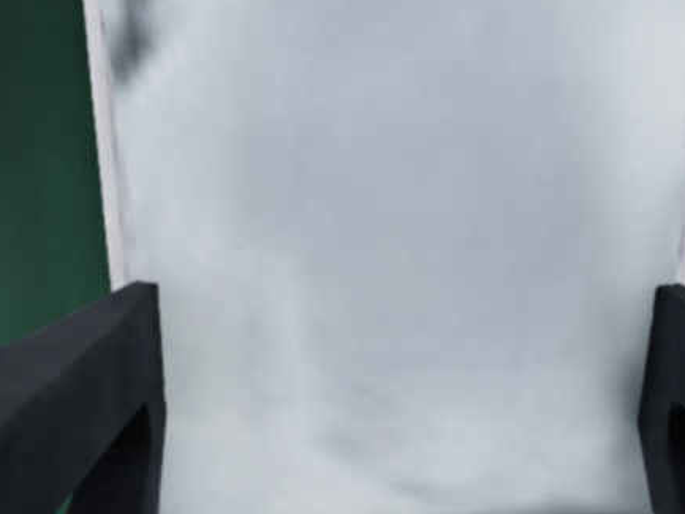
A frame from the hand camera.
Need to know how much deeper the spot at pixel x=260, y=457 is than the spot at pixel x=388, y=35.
Just about 2.6 cm.
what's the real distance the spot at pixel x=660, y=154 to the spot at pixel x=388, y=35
Somewhere around 3.0 cm.
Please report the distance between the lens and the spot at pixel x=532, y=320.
13.5 cm or so.
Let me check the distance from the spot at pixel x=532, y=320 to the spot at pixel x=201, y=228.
3.4 cm or so.
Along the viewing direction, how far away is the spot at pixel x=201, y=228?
Close to 13.3 cm.
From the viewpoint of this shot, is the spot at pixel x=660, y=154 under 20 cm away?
yep
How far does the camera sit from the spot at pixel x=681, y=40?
The spot at pixel x=681, y=40 sits about 12.6 cm away.
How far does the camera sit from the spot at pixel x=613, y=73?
The depth is 12.6 cm.
